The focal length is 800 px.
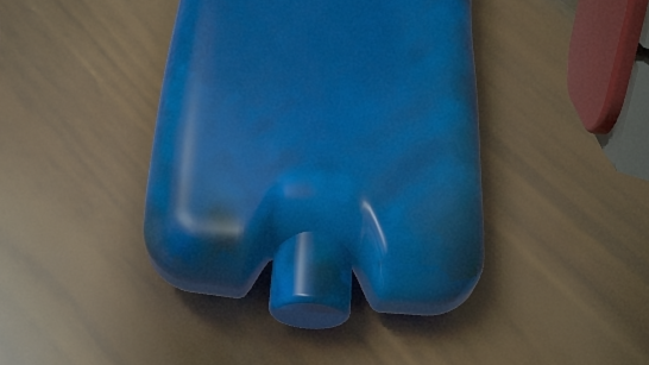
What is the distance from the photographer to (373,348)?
20.9 cm

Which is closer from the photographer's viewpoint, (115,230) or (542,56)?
(115,230)

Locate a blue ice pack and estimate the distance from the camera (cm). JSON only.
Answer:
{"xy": [268, 67], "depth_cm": 21.5}

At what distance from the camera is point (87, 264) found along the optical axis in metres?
0.21

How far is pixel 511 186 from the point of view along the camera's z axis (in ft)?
0.78

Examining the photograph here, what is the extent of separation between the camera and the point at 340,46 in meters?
0.22

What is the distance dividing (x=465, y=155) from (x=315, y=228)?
4.6 centimetres

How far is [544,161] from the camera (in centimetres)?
24.3

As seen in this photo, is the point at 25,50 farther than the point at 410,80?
Yes

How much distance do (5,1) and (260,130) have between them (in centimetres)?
11.0

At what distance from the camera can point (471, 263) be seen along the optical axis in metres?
0.20

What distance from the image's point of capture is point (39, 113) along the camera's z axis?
0.770 ft

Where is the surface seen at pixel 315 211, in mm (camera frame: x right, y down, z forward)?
(-2, 7, 196)

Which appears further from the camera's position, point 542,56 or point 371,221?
point 542,56

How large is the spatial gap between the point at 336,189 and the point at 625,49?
3.78 inches

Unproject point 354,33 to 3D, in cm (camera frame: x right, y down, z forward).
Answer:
(0.8, -4.2, 22.5)

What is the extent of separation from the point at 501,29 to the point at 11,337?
0.585ft

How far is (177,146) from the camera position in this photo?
203 mm
